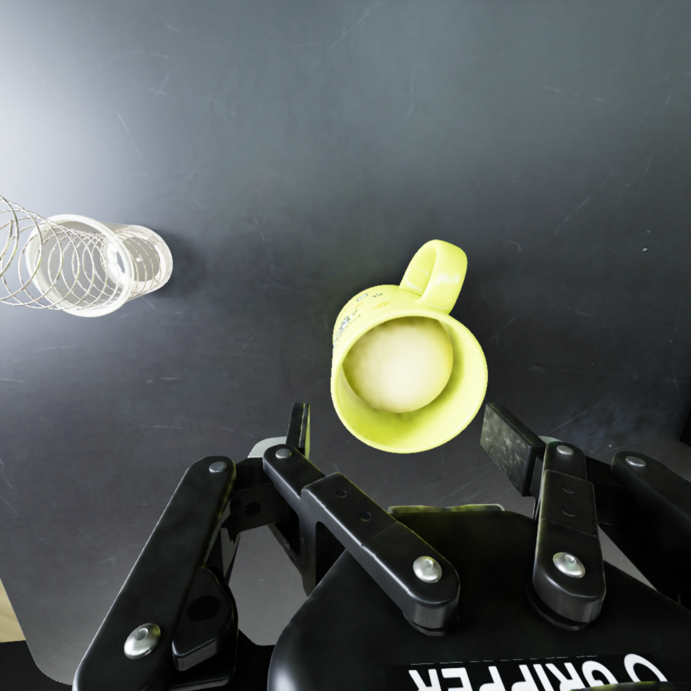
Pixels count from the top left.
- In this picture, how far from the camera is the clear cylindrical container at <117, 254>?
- Close to 25 centimeters.
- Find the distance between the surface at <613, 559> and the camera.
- Close to 36 centimeters.
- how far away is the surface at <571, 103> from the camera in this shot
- The depth is 24 centimeters.
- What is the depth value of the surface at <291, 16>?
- It's about 22 centimeters away.
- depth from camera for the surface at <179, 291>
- Roughly 27 centimeters.
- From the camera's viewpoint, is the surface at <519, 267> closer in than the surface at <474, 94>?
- no
